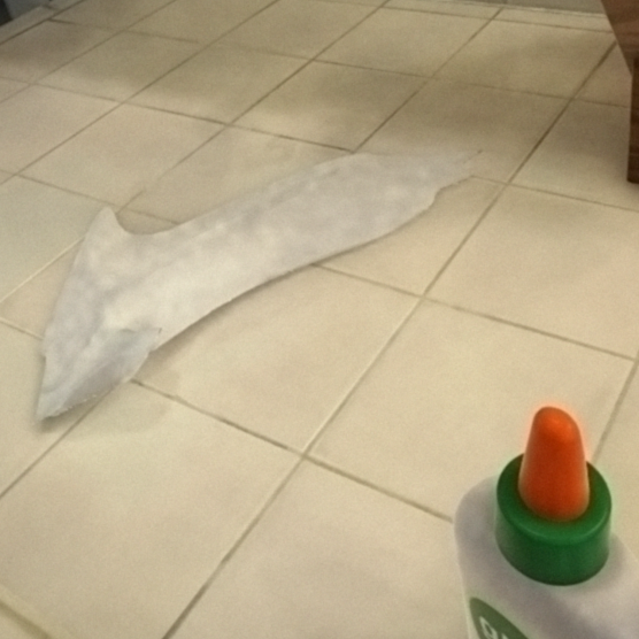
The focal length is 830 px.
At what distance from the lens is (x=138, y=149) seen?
597 mm

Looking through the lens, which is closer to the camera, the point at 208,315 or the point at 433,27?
the point at 208,315

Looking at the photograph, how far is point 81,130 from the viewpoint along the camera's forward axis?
0.636m

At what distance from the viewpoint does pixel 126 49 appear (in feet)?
2.423

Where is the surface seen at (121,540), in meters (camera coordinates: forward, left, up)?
(0.357, 0.080, -0.089)

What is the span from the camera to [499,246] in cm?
45.2

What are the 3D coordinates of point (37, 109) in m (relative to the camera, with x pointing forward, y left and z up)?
(0.674, 0.230, 0.172)

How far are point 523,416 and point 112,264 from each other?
0.247m

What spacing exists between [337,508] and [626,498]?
0.377 ft

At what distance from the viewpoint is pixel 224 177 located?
1.806ft

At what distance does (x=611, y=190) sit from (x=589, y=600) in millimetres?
328

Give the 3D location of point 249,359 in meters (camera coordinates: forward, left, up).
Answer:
(0.421, 0.034, -0.019)

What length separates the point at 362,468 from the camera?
36.2 centimetres

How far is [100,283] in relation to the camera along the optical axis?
46.2 centimetres

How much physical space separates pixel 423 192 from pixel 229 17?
14.47 inches

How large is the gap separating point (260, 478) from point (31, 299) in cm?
20.1

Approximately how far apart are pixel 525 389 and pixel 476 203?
147 millimetres

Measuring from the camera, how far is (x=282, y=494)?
0.359 meters

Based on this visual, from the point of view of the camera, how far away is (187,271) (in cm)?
44.6
